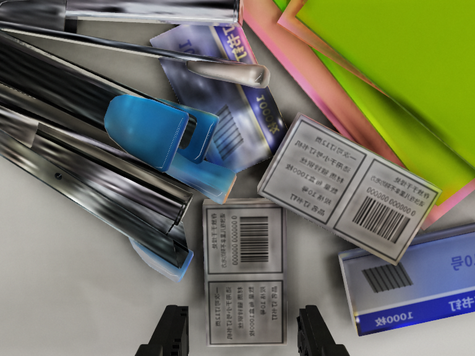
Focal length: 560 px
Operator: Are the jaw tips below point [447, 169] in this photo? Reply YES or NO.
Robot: YES
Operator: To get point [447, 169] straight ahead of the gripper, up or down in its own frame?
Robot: up
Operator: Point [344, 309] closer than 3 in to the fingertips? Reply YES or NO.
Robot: YES
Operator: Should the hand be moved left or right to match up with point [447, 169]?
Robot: right
